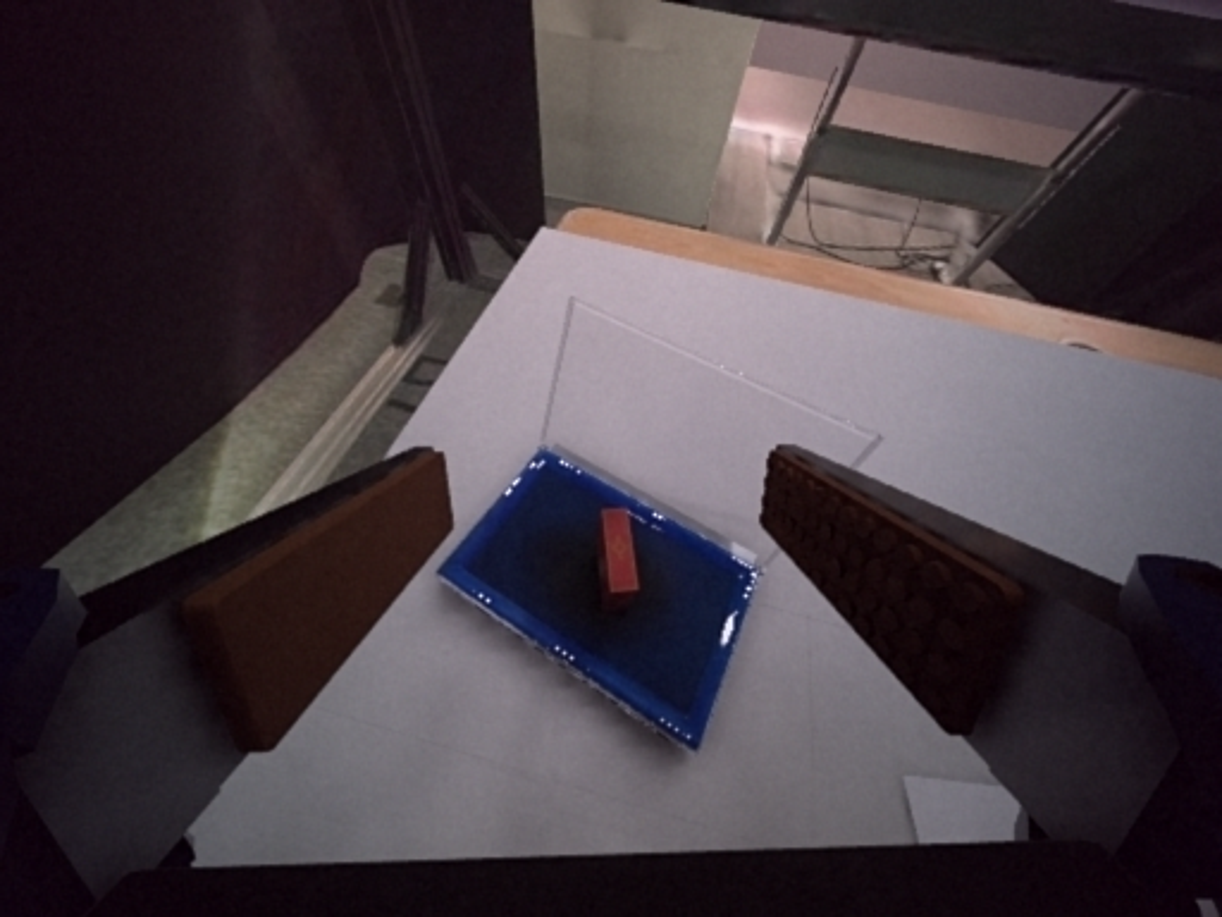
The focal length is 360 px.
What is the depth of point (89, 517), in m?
0.701
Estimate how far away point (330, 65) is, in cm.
87.8
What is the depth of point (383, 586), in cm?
6.1
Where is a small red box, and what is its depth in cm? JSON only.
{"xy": [612, 543], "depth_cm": 13.8}
